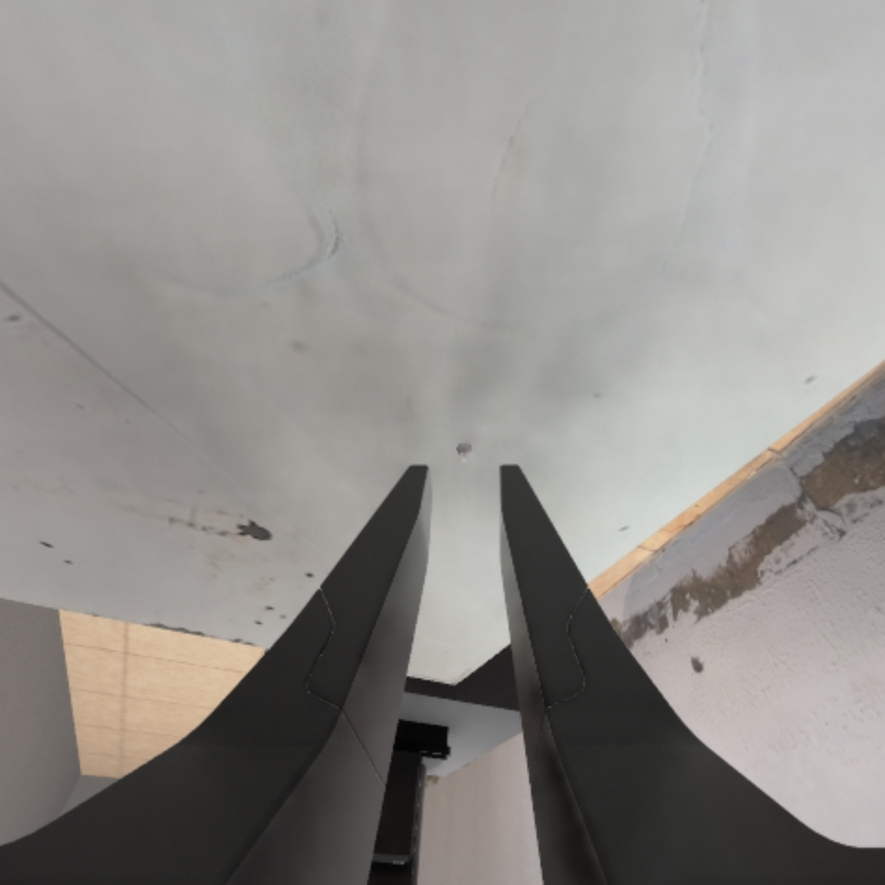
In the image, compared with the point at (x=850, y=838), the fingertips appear higher.
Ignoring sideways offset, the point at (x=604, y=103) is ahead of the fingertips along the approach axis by 1.0 cm.
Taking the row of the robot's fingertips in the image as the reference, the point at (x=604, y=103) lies above it.
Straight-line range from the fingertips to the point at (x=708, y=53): 8.4 cm.
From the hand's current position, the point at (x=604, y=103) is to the right.
